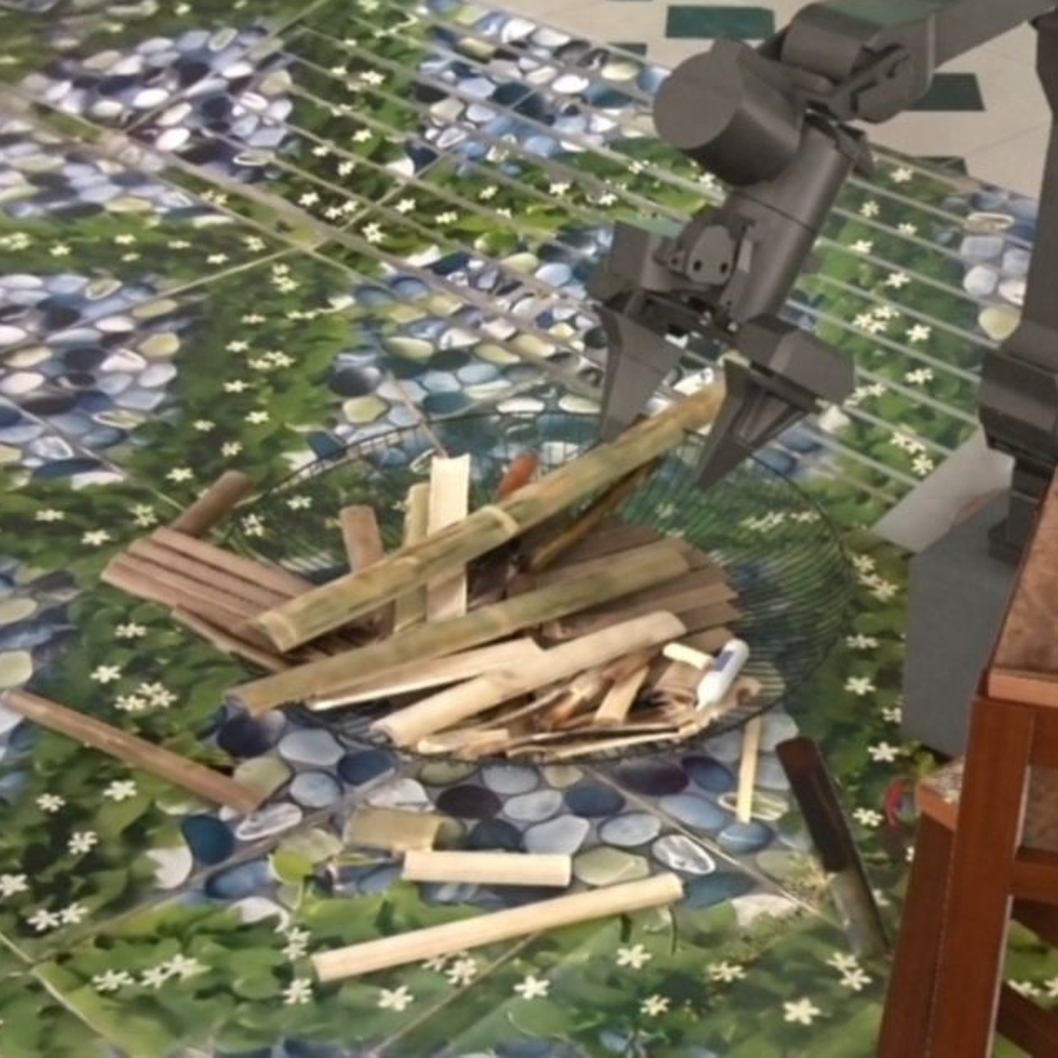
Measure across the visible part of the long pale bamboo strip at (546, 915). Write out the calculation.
Real size ≈ 24.2 cm
Edge pixels: (316, 969), (680, 884)
Apparent size = sqrt((680 - 316)^2 + (969 - 884)^2) = 374 px
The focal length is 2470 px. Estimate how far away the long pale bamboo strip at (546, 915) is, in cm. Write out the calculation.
Distance from the camera = focal length * real size / apparent size = 2470 * 24.2 / 374 = 159.8 cm
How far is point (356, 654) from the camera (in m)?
1.752
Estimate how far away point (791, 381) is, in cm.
133.0
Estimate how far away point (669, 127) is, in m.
1.320
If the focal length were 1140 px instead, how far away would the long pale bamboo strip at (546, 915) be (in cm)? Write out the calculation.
Distance from the camera = focal length * real size / apparent size = 1140 * 24.2 / 374 = 73.8 cm
